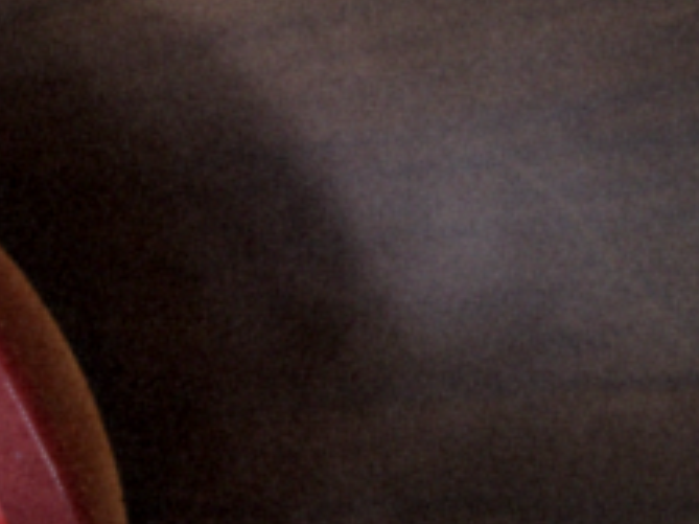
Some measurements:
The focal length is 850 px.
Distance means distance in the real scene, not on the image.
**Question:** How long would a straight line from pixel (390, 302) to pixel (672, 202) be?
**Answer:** about 3.6 centimetres

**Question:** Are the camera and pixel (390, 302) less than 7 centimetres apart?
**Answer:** no

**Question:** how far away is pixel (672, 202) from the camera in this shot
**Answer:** about 10.9 centimetres

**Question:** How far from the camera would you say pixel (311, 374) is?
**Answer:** about 12.5 centimetres

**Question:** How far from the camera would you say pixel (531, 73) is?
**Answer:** about 11.0 centimetres

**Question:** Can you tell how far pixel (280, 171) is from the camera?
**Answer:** about 12.0 centimetres

